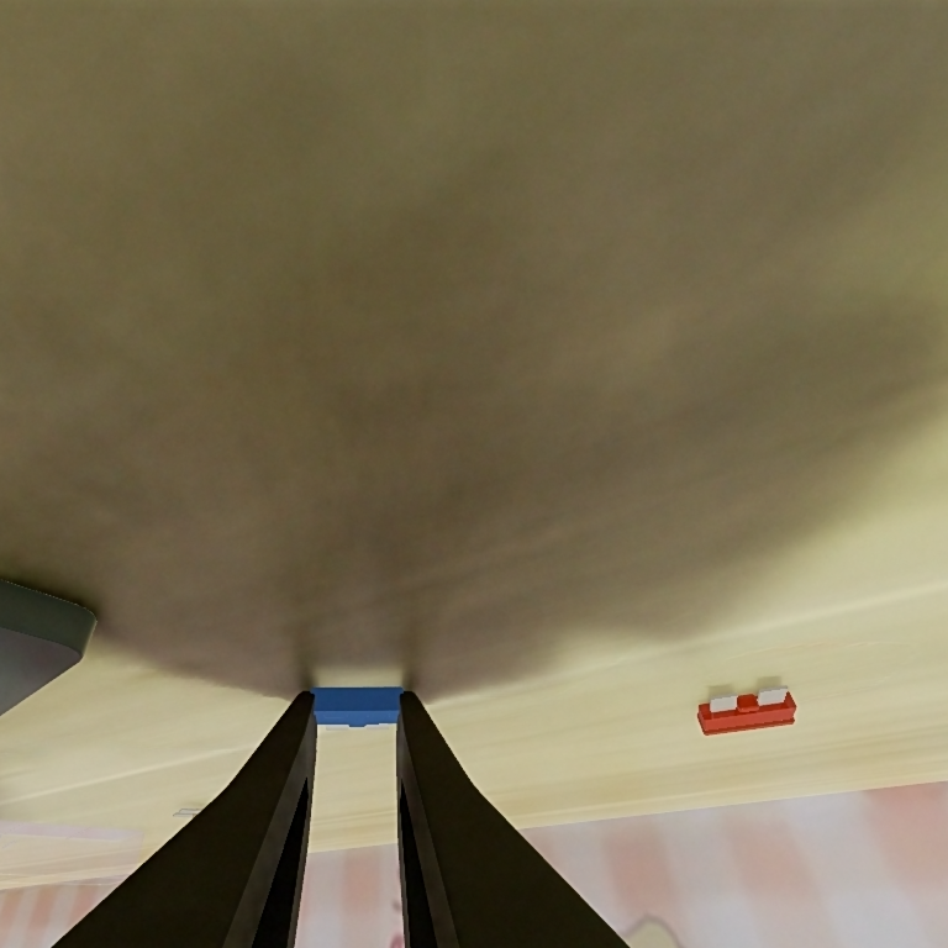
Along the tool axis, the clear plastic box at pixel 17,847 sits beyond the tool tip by 2.3 in.
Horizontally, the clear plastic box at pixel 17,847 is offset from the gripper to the left.
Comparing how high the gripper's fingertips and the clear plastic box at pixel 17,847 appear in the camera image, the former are higher.
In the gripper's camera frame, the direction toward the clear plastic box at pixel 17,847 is down.
